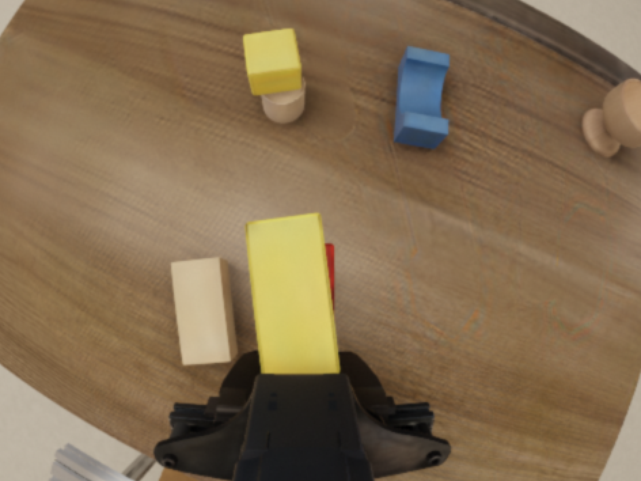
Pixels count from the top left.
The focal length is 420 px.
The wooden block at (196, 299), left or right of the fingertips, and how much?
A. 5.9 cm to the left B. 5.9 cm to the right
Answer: A
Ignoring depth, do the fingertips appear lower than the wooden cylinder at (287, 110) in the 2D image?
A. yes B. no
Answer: A
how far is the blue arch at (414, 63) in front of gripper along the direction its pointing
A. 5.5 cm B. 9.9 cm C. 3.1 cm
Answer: B
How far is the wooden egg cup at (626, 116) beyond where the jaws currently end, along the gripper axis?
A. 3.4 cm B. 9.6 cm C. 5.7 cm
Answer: C
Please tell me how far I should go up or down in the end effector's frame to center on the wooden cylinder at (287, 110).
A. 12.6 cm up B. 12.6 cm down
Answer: A
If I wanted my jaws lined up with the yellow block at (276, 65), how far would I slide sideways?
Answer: 1.3 cm to the left
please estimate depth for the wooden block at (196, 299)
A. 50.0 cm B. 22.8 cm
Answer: B
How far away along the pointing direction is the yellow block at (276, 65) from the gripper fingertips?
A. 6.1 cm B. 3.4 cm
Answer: A
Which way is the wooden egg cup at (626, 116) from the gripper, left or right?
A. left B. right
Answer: B
